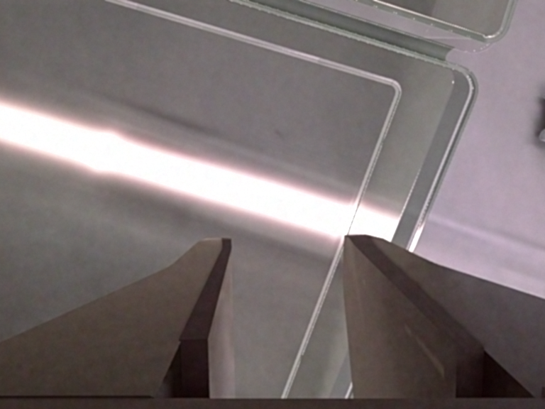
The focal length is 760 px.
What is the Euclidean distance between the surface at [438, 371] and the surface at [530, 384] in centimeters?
approximately 1.6 cm
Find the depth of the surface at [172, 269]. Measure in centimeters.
approximately 11.0 cm
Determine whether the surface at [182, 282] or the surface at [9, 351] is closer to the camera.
the surface at [9, 351]
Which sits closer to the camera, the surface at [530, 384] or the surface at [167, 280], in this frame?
the surface at [530, 384]
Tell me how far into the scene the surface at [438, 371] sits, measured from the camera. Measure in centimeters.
approximately 8.1 cm
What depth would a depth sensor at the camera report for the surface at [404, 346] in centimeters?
approximately 9.5 cm
